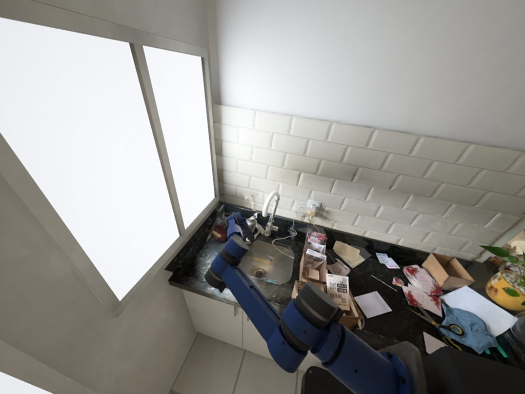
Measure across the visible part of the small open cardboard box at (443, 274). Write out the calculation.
Real span ≈ 19.2 cm
Edge pixels: (434, 282), (459, 262)
Apparent span = √((459 − 434)² + (282 − 262)²) = 32 px
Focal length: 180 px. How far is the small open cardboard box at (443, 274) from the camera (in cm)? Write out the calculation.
Distance = focal length × real span ÷ apparent span = 180 × 19.2 ÷ 32 = 108.0 cm
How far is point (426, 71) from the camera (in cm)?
76.7
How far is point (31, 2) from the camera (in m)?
0.34
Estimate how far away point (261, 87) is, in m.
0.96
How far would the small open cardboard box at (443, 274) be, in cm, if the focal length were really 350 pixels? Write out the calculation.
Distance = focal length × real span ÷ apparent span = 350 × 19.2 ÷ 32 = 210.0 cm
